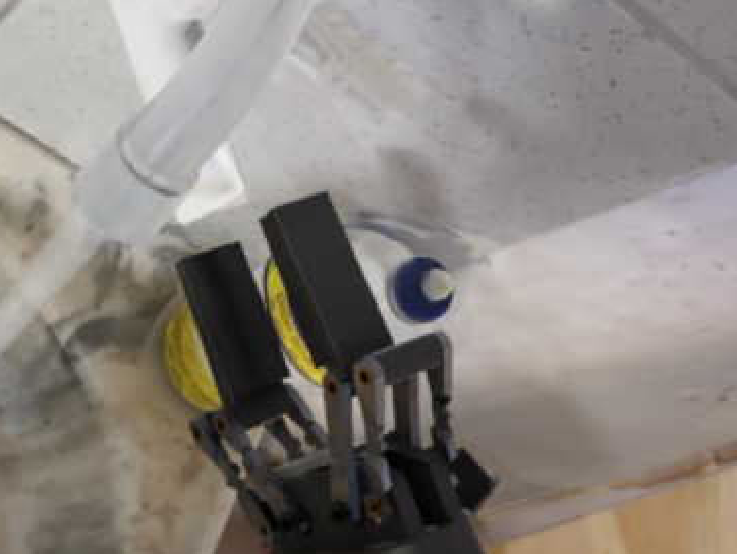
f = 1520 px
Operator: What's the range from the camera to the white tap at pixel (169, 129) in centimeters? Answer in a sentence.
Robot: The camera is 35.2cm from the white tap at pixel (169, 129).
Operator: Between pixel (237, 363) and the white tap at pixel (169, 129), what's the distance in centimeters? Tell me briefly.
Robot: Around 20.8cm.
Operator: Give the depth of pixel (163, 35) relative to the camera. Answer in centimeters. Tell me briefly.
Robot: About 52.7cm from the camera.
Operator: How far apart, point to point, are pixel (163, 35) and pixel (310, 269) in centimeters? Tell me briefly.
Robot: About 10.0cm apart.
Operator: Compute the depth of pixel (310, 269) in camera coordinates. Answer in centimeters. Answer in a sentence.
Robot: It's about 49.8cm away.
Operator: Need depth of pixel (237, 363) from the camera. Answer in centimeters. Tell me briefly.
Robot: Close to 55.0cm.
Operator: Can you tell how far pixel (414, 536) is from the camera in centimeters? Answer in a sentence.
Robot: It's roughly 49.0cm from the lens.
